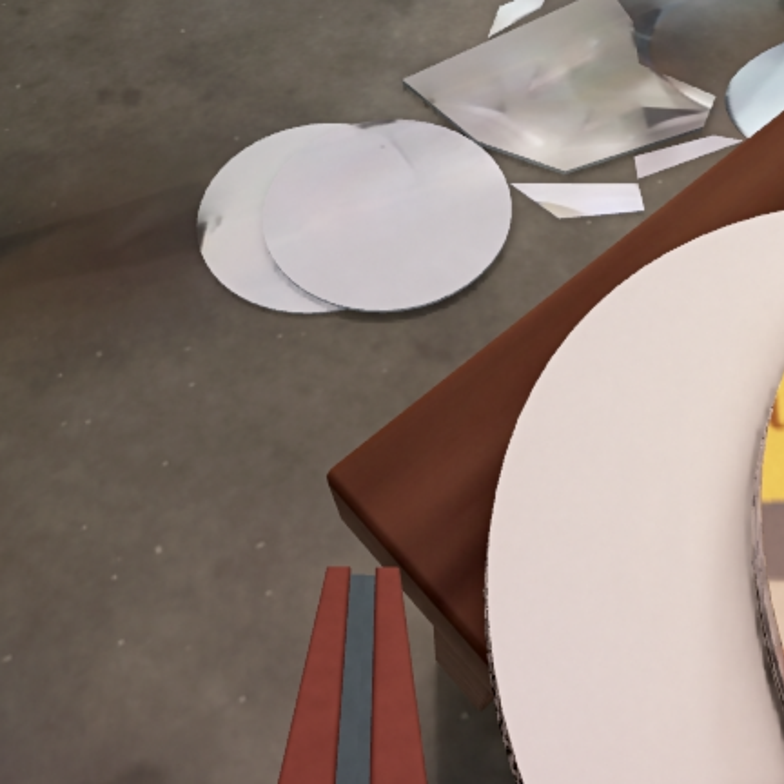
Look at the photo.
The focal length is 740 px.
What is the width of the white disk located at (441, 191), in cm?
20.3 cm
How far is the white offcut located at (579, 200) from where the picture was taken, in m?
0.606 m
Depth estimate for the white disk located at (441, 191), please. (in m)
0.613 m
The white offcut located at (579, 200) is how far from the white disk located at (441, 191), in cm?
11.3 cm
